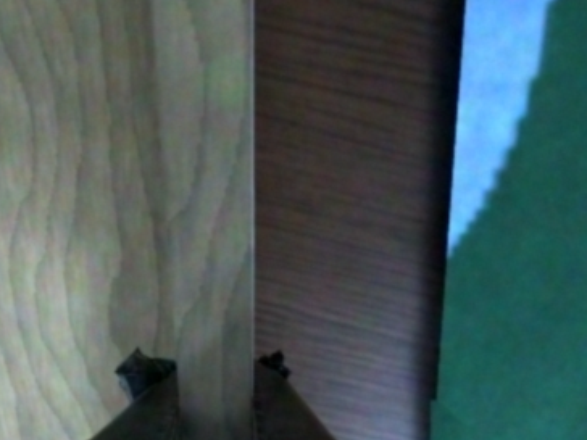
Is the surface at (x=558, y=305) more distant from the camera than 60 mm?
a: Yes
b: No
a
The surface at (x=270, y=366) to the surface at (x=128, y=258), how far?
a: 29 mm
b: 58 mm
a
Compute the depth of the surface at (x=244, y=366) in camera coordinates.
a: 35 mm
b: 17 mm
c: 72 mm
c
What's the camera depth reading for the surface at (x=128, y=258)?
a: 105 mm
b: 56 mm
a
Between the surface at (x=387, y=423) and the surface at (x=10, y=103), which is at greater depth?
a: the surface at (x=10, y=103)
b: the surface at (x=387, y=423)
b
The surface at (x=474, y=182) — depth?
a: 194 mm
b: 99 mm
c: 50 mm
b
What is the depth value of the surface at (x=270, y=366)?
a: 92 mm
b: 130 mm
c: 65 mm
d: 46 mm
a
